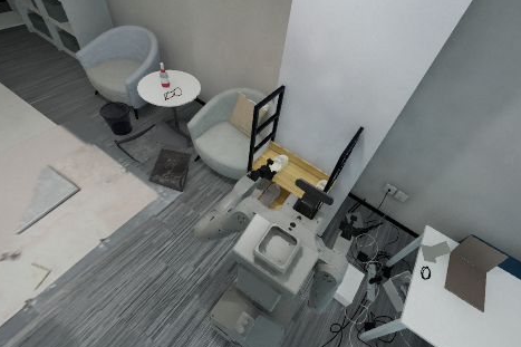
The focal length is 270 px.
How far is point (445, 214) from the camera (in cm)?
246.7
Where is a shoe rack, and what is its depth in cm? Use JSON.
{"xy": [290, 170], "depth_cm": 201.3}
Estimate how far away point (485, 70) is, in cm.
167.0
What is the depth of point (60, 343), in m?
1.789
